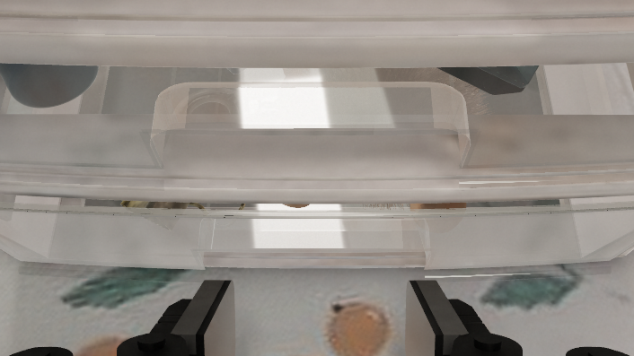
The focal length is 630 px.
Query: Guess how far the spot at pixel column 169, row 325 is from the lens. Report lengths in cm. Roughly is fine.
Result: 14 centimetres.
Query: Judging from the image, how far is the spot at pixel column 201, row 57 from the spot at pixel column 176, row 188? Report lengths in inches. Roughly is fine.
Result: 2 inches.
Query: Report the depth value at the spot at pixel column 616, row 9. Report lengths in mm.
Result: 103 millimetres.
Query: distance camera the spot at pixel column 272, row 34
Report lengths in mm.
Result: 104 millimetres.
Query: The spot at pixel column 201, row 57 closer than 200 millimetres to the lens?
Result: Yep.
